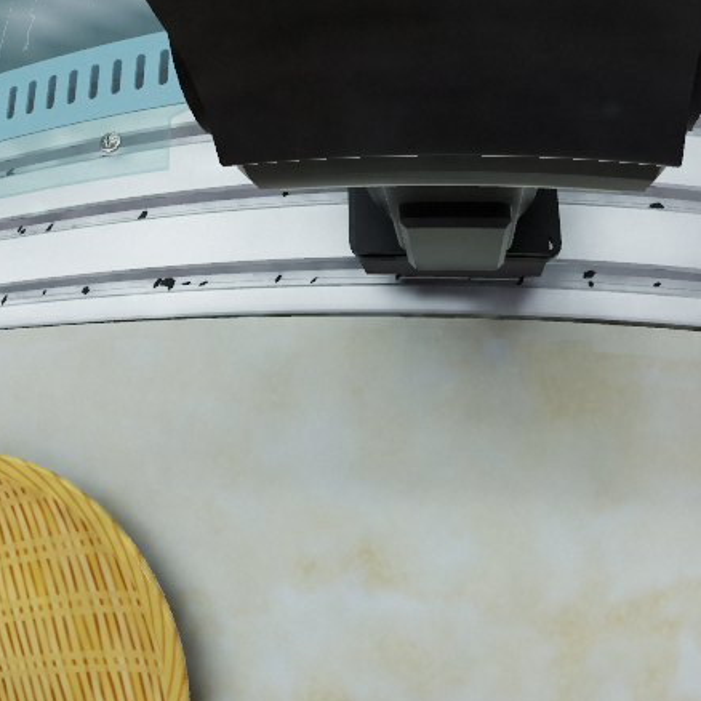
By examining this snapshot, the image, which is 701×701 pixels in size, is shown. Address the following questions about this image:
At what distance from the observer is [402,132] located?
0.290ft

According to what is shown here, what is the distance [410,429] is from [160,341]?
0.312ft

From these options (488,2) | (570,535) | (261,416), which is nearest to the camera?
(488,2)

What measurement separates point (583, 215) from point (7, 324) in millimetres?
224

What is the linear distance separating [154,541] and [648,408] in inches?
7.05

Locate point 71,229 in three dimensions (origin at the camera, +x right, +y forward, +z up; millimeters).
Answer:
(-109, 256, 52)

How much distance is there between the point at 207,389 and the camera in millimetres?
237

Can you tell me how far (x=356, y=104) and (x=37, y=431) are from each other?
0.210m

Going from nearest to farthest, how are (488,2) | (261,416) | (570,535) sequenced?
(488,2) < (570,535) < (261,416)

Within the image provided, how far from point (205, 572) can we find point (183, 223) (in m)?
0.129

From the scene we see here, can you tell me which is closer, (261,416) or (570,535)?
(570,535)

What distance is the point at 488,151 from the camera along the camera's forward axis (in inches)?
3.49

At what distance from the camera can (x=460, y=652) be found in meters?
0.210

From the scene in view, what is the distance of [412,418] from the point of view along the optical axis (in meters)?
0.225

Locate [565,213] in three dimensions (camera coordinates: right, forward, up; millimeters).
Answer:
(75, 228, 48)

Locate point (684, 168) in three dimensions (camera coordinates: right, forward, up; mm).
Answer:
(122, 224, 68)

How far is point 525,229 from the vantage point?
0.201 metres

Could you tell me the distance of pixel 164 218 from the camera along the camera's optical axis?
25.0cm

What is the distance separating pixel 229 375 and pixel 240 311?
2.3 cm

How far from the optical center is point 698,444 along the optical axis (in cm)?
20.9

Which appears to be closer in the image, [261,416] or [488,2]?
[488,2]

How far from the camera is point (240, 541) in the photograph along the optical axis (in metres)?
0.227
